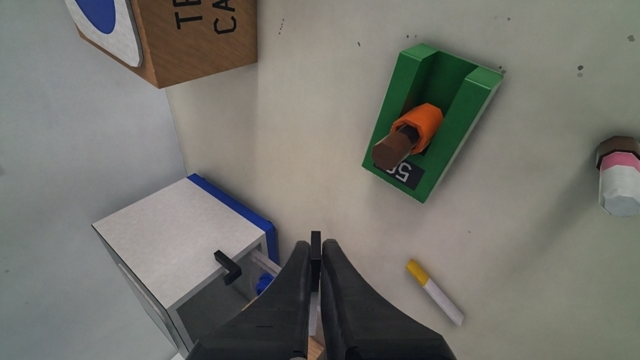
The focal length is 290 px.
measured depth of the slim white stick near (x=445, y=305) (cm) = 28
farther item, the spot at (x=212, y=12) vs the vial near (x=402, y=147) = spot at (x=212, y=12)
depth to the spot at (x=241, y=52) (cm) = 28
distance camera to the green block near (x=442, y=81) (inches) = 8
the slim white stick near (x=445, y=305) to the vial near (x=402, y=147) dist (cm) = 19
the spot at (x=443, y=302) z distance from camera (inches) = 11
